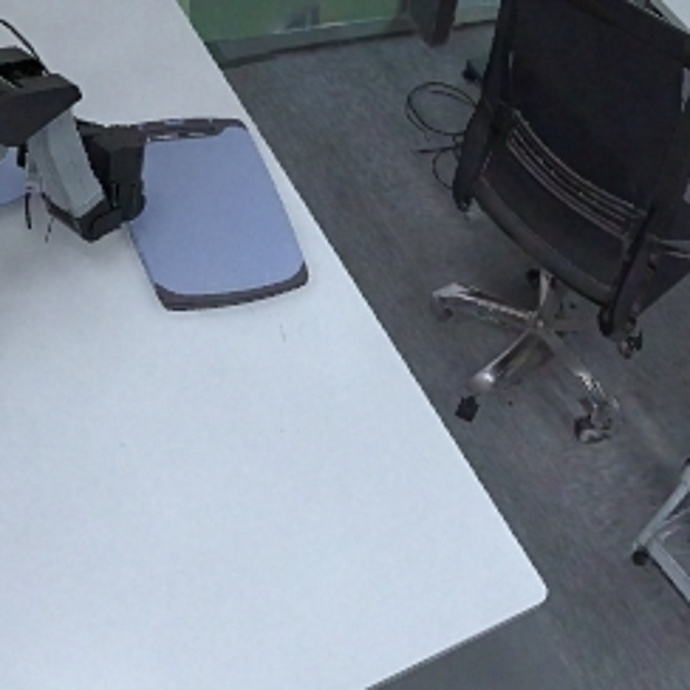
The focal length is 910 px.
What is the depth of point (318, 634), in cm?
113.1
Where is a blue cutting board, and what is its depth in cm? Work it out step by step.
Position in the image: (205, 219)
Edge pixels: (134, 231), (274, 185)
Apparent span = sqrt((274 - 134)^2 + (231 - 185)^2) = 147 px
Actual span: about 24.3 cm
Depth = focal length * actual span / apparent span = 910 * 24.3 / 147 = 150.4 cm
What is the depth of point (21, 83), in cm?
101.9
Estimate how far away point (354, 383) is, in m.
1.346
